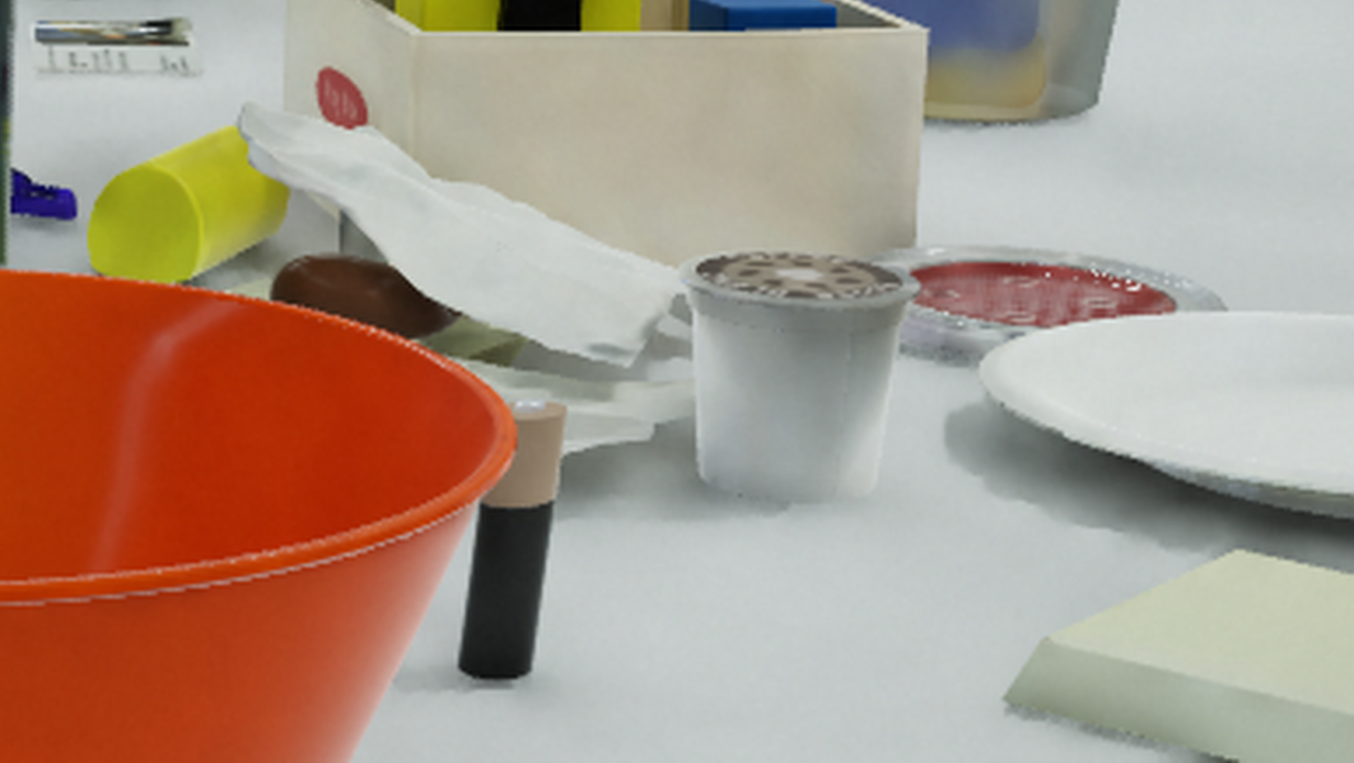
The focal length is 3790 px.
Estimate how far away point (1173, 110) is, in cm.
118.8
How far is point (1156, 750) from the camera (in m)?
0.607
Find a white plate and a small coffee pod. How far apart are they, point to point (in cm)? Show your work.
White plate: pixel (1317, 421), depth ~ 80.5 cm
Small coffee pod: pixel (767, 432), depth ~ 73.7 cm
Offset in the image plane ~ 12.7 cm
Depth offset = 80.5 - 73.7 = 6.8 cm
Straight-line distance = sqrt(offset in the image plane**2 + depth offset**2) = sqrt(12.7**2 + 6.8**2) = 14.4 cm
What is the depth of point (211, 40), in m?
1.263
